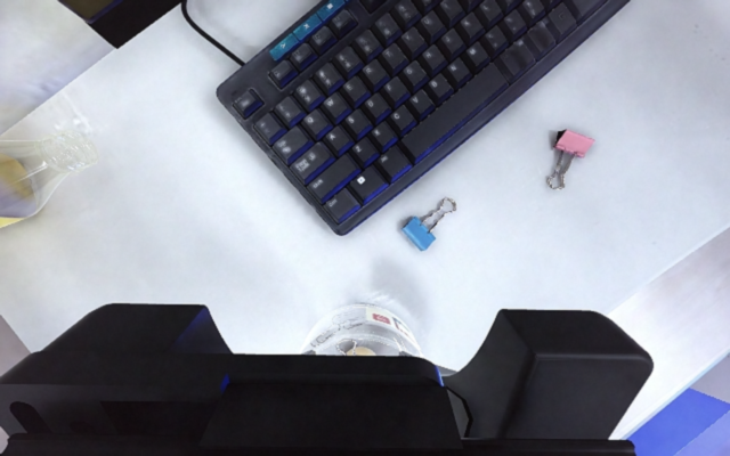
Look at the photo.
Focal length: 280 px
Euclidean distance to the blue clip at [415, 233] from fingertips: 11.2 centimeters
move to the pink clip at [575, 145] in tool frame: right 18.0 centimeters, up 9.0 centimeters, forward 13.5 centimeters
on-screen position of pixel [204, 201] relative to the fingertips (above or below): above
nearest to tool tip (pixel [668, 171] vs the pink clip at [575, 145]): the pink clip at [575, 145]
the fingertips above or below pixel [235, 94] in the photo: below
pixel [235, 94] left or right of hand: left
